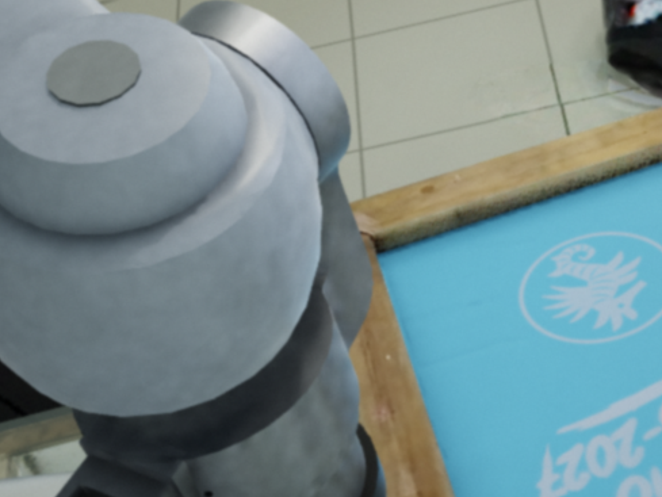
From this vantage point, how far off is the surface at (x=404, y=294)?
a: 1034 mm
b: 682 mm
a

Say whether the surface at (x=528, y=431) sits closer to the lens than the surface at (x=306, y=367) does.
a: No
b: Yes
a

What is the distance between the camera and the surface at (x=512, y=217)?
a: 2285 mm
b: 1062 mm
b

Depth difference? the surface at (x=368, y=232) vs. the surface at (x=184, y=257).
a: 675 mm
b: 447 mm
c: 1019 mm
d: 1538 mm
a

